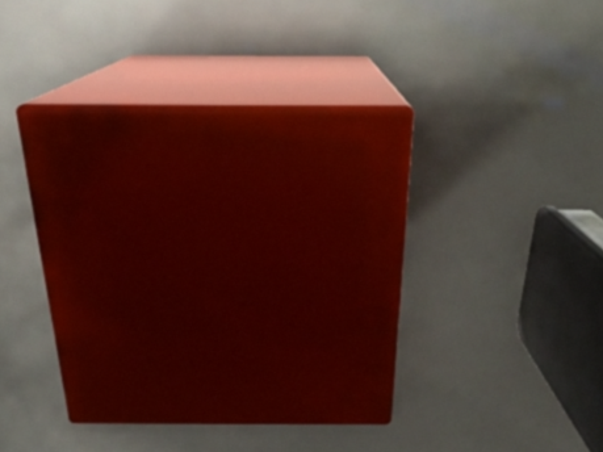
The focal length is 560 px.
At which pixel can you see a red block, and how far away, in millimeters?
(234, 180), 71 millimeters

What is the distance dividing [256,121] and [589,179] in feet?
0.290

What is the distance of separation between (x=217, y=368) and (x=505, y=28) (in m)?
0.085

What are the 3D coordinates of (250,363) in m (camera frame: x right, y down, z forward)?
(-0.007, 0.020, 0.083)

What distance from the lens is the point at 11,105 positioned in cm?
11.6

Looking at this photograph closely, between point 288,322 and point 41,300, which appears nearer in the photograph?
point 288,322

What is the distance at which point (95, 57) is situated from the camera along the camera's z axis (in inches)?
4.41

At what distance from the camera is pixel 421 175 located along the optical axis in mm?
123

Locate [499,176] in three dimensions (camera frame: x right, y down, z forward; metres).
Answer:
(0.044, -0.011, 0.123)

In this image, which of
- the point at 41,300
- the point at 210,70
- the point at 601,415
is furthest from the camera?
the point at 41,300

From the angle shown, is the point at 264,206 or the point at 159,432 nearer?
the point at 264,206

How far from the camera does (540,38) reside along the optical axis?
4.35 inches

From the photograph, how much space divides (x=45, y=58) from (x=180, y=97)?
0.189 ft

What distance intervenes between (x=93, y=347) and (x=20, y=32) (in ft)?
0.226

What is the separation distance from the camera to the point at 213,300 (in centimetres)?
7.8

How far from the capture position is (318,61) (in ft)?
0.342

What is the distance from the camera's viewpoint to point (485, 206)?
0.413 feet

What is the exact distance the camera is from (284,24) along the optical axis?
0.109 meters
